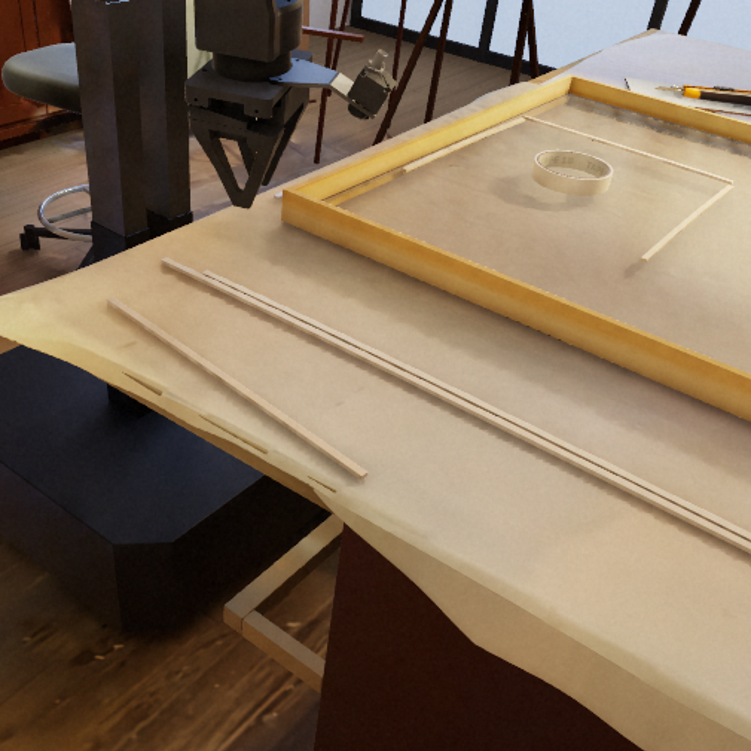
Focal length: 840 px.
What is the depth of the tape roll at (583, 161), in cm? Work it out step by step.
Actual size ≈ 7.8 cm
Edges: (534, 163), (609, 182)
Size in pixels = √((609 − 534)² + (182 − 163)²) = 77 px
Depth = focal length × actual size ÷ size in pixels = 840 × 7.8 ÷ 77 = 85.1 cm
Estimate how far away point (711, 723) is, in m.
0.392
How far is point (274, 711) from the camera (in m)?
1.321
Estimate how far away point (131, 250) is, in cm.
70.0
